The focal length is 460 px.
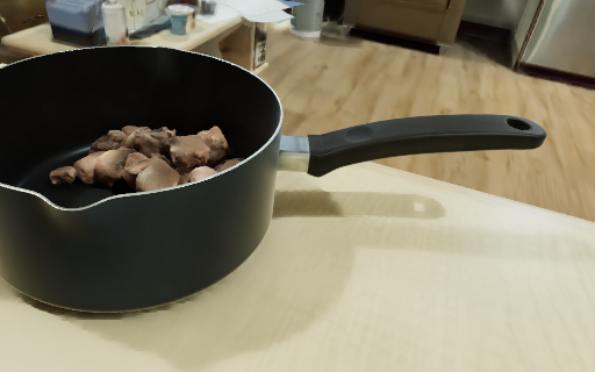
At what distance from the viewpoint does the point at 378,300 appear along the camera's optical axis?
0.30 m

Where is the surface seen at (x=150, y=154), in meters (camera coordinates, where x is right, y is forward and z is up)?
(-0.118, 0.366, 0.026)

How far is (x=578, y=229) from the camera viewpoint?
1.266ft

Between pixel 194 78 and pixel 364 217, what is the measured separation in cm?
18.4

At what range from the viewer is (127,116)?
0.40 metres

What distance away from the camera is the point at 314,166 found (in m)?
0.31

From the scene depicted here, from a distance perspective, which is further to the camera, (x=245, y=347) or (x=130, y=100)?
(x=130, y=100)

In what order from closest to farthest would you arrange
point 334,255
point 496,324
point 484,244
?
point 496,324, point 334,255, point 484,244

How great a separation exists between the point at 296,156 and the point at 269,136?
0.05m

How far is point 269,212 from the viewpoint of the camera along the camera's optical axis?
1.044 feet

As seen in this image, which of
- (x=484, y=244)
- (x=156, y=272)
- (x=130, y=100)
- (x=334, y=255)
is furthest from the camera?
(x=130, y=100)

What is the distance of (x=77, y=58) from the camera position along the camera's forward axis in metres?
0.36

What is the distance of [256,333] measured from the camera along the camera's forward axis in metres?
0.27

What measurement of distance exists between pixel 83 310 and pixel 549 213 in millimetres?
375

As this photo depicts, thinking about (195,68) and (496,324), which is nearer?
(496,324)

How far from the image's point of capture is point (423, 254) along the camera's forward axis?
0.34m

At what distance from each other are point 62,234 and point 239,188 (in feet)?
0.30

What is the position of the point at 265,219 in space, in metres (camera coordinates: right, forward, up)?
(-0.022, 0.313, -0.023)

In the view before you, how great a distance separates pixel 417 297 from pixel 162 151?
226 mm

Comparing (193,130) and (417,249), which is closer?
(417,249)

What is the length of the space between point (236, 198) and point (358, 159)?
96 millimetres

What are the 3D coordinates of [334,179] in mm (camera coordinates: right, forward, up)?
(33, 409, 6)

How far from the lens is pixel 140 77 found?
387 mm
